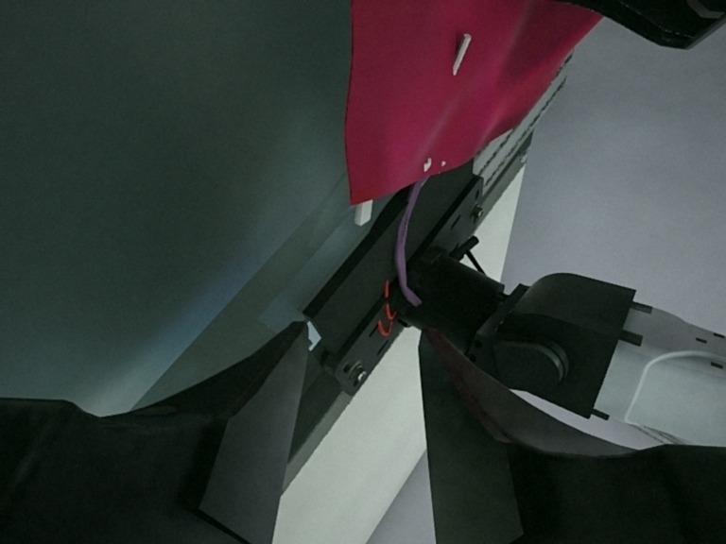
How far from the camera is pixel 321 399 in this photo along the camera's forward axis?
1.113ft

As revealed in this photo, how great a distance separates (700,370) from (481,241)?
291 millimetres

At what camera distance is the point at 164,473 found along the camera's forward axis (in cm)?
5.5

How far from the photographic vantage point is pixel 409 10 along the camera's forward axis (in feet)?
0.584

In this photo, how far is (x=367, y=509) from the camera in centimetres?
73.8

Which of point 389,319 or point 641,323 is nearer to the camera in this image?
point 641,323

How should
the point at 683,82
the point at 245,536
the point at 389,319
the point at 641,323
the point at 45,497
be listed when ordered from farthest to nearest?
the point at 683,82 → the point at 389,319 → the point at 641,323 → the point at 245,536 → the point at 45,497

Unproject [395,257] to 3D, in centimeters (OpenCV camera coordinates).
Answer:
(2.2, -1.0, 28.9)

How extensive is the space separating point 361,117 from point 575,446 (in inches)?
6.56

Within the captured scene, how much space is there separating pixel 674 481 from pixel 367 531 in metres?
0.969

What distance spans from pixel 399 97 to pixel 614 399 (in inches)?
8.20

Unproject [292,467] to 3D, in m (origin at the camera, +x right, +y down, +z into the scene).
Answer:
(-0.060, 0.167, 0.369)

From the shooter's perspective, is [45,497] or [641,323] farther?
[641,323]

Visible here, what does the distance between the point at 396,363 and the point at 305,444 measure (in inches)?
4.95

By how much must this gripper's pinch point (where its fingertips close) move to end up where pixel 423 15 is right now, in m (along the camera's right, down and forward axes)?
(0.025, -0.127, 0.042)

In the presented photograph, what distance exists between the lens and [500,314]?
0.299m

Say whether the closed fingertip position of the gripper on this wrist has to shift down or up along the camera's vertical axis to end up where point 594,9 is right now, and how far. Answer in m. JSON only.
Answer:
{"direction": "up", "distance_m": 0.148}

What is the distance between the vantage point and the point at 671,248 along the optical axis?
0.561 m

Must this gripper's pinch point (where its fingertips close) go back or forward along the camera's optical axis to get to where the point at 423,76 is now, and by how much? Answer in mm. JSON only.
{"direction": "forward", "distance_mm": 65}

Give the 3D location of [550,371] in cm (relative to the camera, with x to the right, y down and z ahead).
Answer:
(10.9, 5.8, 25.2)

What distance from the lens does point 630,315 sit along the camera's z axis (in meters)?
0.263

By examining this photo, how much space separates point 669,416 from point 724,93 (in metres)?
0.333

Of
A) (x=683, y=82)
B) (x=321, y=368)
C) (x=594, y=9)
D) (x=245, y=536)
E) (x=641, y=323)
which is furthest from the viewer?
(x=683, y=82)

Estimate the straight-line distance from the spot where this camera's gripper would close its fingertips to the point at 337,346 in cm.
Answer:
15.2

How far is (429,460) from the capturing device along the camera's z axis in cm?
12.7

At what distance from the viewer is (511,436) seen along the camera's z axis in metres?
0.067

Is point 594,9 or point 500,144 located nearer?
point 594,9
